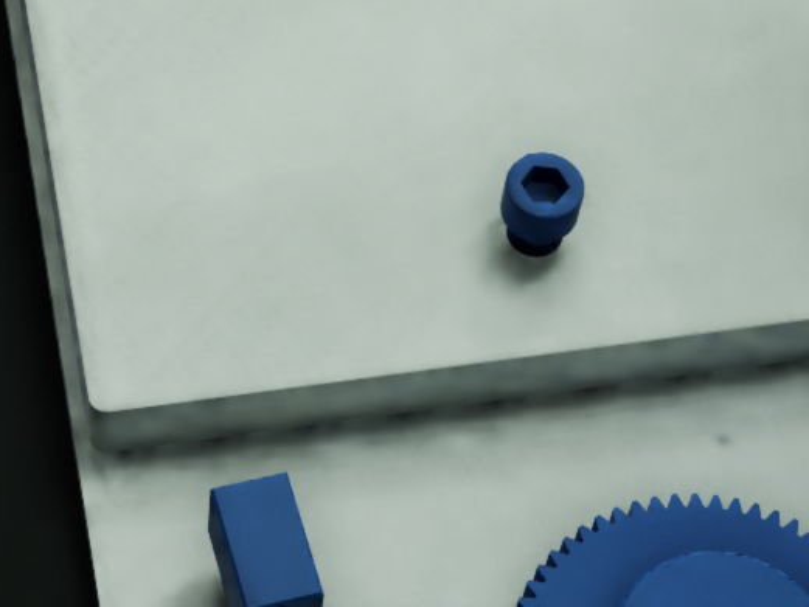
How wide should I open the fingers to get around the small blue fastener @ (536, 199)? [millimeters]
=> The physical width of the small blue fastener @ (536, 199) comes out to 13 millimeters.
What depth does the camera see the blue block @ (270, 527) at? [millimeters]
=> The distance from the camera to the blue block @ (270, 527) is 407 millimeters.
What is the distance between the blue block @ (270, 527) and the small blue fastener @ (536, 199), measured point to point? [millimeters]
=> The distance of the blue block @ (270, 527) from the small blue fastener @ (536, 199) is about 73 millimeters.
